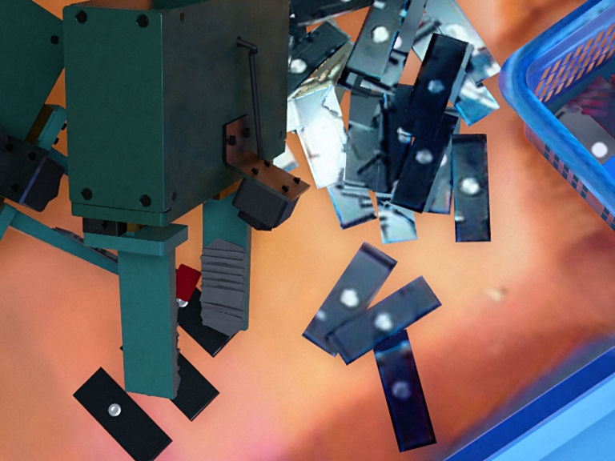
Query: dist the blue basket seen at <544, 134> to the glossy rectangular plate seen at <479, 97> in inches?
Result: 4.3 inches
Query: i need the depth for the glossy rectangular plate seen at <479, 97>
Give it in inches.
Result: 27.3 inches
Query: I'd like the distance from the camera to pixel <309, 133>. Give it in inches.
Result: 27.1 inches
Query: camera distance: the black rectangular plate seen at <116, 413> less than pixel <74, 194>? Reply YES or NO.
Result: NO
